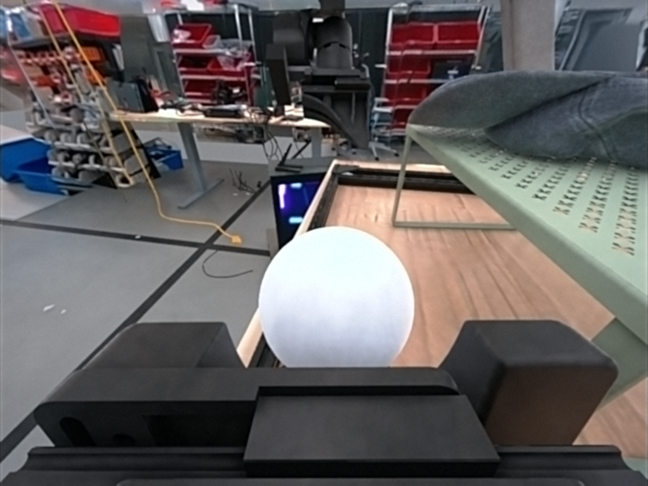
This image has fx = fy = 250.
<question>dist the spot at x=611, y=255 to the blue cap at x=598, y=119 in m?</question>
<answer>0.127 meters</answer>
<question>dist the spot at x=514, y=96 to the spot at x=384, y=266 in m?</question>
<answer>0.194 meters</answer>
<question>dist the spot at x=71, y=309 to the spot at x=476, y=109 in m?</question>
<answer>1.912 meters</answer>
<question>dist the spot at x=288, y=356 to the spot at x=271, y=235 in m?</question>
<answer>1.651 meters</answer>
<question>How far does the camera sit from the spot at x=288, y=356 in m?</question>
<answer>0.077 meters</answer>
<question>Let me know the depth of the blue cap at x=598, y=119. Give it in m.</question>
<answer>0.159 meters</answer>
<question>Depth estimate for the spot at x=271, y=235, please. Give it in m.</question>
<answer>1.689 meters</answer>
